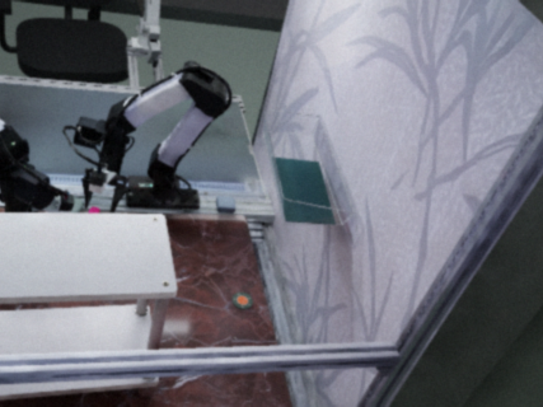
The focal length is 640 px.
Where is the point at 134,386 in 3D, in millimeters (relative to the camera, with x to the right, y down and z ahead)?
(-274, 364, 1271)

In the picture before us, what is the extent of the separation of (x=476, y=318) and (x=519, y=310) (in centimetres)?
12.1

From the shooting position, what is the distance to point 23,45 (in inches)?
106.09

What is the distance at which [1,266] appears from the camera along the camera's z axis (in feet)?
3.458

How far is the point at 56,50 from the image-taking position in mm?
2724

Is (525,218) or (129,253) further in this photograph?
(129,253)

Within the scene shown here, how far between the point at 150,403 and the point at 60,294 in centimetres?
39.4

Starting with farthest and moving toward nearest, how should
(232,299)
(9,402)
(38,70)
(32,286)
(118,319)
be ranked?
1. (38,70)
2. (232,299)
3. (118,319)
4. (9,402)
5. (32,286)

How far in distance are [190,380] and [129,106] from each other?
0.663m

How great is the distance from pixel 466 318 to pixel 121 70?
198.6cm

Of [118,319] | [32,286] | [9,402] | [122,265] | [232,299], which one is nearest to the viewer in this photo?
[32,286]

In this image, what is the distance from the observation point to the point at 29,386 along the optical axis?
1213 millimetres

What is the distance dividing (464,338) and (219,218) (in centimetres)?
79.5

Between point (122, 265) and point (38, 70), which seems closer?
point (122, 265)

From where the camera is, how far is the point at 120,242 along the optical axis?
1157mm

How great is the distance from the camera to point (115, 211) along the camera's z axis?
1698 millimetres

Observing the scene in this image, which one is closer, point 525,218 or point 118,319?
point 525,218

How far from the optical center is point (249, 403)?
1.370m

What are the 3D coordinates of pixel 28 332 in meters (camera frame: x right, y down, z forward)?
(-0.495, 0.263, 1.296)

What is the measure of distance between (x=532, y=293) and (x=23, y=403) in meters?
0.966

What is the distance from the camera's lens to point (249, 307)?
156.0 cm

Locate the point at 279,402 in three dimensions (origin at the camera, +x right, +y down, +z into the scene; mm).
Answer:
(16, 432, 1389)

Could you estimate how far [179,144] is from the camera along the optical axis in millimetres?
1619
